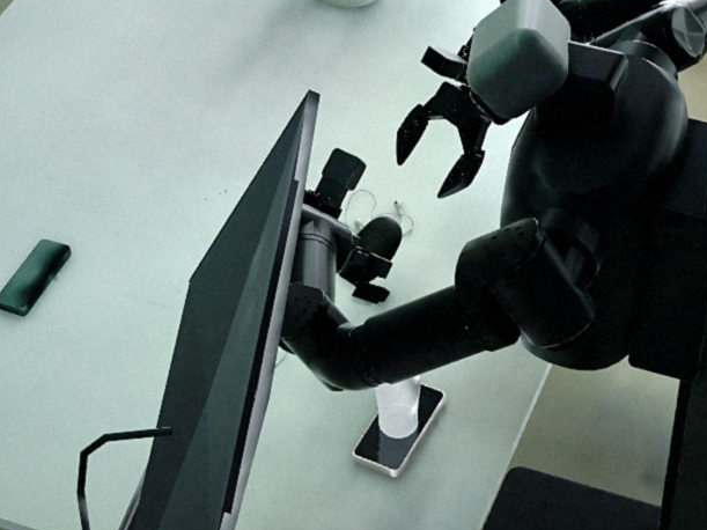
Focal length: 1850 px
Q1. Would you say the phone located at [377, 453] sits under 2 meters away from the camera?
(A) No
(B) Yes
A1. A

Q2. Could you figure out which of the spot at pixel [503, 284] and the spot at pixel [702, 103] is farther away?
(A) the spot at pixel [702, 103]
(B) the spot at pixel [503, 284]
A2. A

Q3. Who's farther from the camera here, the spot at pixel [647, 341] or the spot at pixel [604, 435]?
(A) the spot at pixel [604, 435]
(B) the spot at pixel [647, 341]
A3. A

